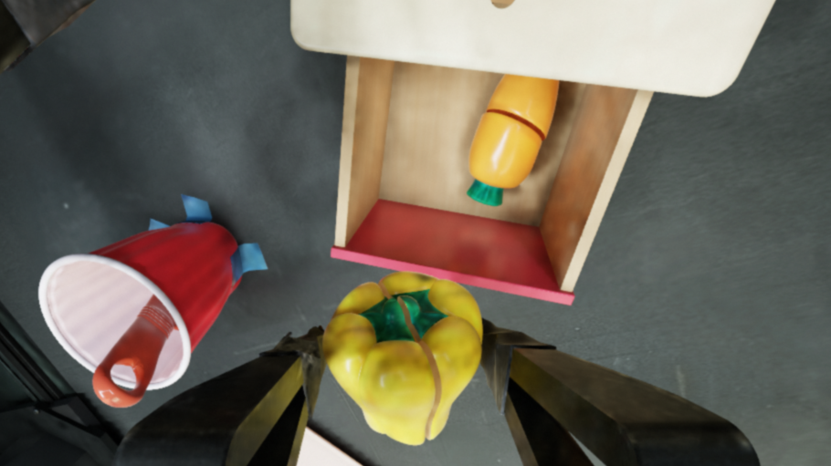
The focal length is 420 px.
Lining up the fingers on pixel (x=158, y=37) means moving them 15.4 centimetres left and 9.5 centimetres up.
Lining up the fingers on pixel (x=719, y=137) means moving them 18.1 centimetres right and 4.6 centimetres up.
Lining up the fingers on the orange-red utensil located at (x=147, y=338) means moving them 12.6 centimetres left and 4.1 centimetres down.
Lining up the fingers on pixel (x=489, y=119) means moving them 4.9 centimetres right and 5.7 centimetres up.
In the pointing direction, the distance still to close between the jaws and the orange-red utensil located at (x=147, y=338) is 4.8 centimetres.
